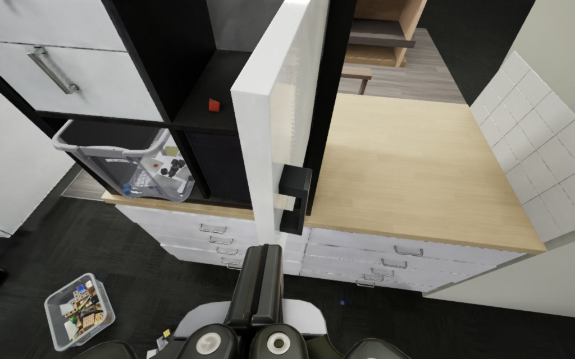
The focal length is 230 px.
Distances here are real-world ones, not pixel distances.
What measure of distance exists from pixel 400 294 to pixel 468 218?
0.89 metres

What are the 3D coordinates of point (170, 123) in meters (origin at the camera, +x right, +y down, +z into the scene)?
(-0.283, -0.135, 0.563)

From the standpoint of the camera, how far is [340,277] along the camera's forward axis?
1394 mm

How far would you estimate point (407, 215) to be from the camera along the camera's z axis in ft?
2.86

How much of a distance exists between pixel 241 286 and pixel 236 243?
1.12m

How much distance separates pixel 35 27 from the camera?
412 mm

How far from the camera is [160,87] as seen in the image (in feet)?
1.66

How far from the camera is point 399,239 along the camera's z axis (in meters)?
0.88

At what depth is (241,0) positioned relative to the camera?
2.185ft

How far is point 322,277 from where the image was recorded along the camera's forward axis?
1442 millimetres

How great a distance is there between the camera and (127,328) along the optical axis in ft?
4.52

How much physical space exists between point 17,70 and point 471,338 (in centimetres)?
222.6

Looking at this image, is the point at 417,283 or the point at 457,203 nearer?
the point at 457,203

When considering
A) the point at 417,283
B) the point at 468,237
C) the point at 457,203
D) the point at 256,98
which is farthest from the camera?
the point at 417,283

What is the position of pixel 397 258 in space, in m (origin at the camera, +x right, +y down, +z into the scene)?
(0.482, 0.345, 1.019)

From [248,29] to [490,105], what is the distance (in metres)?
1.17

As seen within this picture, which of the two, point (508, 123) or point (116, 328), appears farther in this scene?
point (116, 328)
